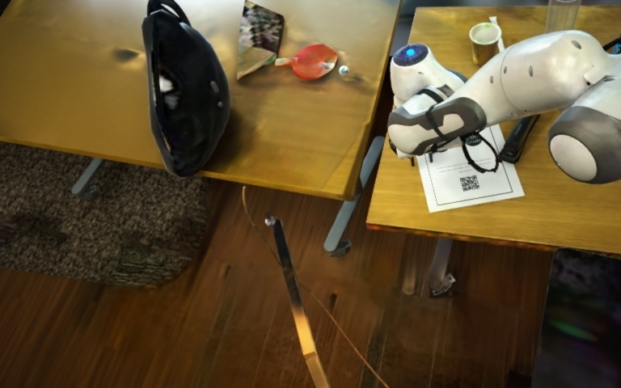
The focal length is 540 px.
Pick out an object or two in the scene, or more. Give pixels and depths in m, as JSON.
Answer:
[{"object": "rucksack", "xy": [181, 65], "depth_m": 1.331}, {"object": "brown paper cup", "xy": [485, 39], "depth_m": 1.450}, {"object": "black stapler", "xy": [513, 156], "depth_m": 1.285}, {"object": "bat", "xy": [306, 60], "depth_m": 1.601}]

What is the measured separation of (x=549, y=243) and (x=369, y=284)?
3.014 ft

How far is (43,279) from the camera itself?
92.15 inches

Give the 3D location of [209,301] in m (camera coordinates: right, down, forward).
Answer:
(-0.397, 0.422, 2.107)

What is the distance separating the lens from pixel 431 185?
4.269ft

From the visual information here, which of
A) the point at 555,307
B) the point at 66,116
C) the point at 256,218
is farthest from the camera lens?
the point at 256,218

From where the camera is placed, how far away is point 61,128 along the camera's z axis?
170.0cm

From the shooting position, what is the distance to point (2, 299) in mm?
2332

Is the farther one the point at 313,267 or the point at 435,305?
the point at 313,267

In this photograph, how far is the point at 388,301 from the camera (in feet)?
6.40

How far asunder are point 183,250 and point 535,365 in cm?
160.1

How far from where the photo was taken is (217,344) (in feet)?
6.58

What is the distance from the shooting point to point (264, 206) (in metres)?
2.29

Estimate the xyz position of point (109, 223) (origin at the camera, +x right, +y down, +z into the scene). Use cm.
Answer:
(-90.2, 13.3, 241.9)

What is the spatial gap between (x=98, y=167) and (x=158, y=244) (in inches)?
20.18

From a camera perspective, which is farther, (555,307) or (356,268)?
(356,268)

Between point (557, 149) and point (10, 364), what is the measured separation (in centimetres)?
224.1

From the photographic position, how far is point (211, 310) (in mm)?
2084
